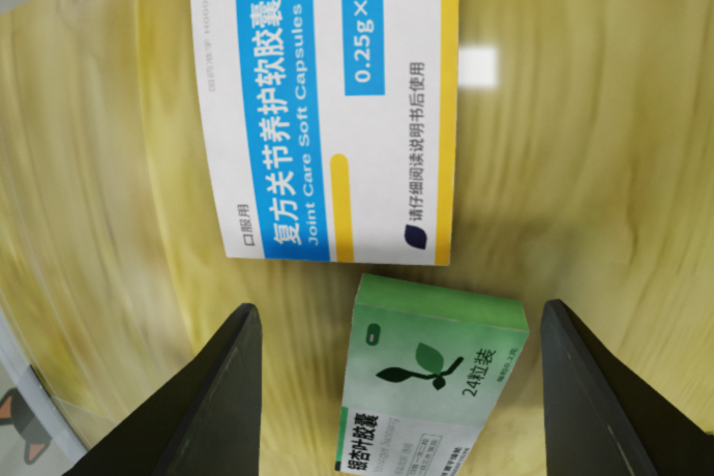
<question>Tell the distance of the fingers tips to point (294,329). [centimetres] Number only.</question>
<answer>7.9</answer>
